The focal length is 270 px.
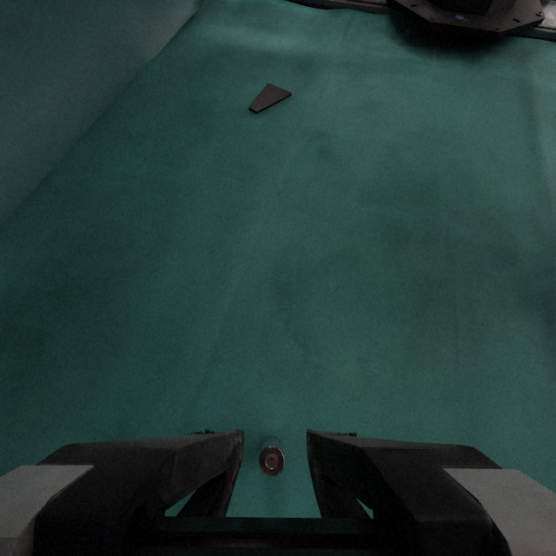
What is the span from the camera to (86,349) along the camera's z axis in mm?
194

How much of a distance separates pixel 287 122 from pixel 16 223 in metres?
0.28

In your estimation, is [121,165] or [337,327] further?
[121,165]

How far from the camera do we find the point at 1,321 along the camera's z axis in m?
0.20

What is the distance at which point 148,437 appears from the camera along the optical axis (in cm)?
17.1

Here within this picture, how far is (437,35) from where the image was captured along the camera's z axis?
38.1cm

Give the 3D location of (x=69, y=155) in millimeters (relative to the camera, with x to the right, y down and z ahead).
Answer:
(-214, -126, 278)

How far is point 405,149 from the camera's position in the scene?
0.940ft

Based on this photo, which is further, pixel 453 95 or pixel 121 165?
pixel 453 95

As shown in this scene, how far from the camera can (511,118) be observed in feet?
1.02

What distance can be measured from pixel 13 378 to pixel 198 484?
19.7 centimetres

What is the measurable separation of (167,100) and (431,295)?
351mm

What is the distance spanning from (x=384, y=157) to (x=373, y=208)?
0.07m

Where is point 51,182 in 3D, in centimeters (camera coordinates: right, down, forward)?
(-21.8, -9.3, 26.2)

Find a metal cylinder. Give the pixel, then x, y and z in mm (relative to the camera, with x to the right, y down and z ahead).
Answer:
(271, 456), at (-3, 84, 127)

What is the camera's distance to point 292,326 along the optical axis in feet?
0.67

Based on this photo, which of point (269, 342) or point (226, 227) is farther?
point (226, 227)

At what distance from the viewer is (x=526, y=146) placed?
29.1 cm
